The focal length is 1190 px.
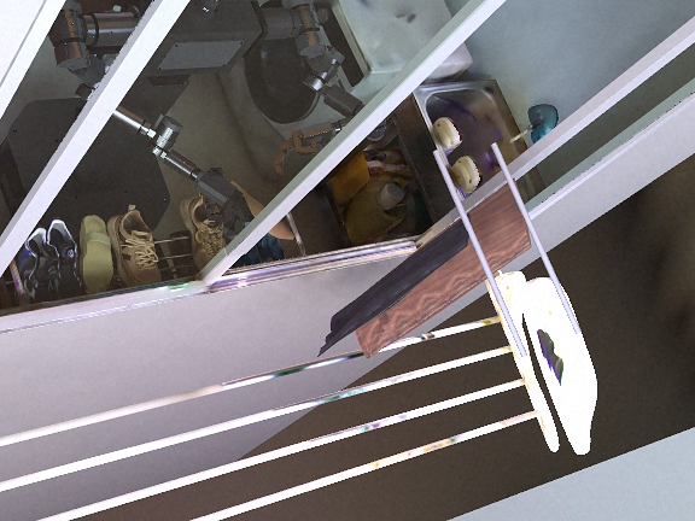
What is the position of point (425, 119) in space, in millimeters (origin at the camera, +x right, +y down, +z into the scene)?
(294, -531, 4502)

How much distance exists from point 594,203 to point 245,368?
1471 mm

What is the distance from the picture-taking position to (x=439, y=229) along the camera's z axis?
3805mm

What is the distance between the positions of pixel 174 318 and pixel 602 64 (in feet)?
6.160

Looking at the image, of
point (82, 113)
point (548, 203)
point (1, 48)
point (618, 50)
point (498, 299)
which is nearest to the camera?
point (1, 48)

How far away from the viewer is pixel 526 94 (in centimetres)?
468.3

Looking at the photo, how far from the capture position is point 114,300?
3198 millimetres

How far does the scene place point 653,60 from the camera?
10.018 ft

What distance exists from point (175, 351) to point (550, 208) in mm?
1360

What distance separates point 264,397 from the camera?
17.570ft

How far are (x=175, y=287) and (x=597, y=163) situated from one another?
1.417 metres

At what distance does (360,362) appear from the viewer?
5436 mm

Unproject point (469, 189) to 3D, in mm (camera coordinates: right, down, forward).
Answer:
(456, -263, 4439)

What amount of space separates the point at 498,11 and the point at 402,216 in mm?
902

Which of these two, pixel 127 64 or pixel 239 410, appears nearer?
pixel 127 64

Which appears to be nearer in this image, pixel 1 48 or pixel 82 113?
pixel 1 48

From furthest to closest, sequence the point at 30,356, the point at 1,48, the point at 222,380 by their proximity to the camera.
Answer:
1. the point at 222,380
2. the point at 30,356
3. the point at 1,48

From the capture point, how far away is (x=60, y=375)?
3.710 meters

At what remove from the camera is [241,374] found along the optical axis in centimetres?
470.9

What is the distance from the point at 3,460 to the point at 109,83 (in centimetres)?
283.9

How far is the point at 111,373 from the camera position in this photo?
3.919m

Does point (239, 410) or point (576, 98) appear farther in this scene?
point (239, 410)

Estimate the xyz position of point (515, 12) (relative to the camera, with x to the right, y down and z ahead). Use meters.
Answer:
(0.659, -0.971, 4.665)
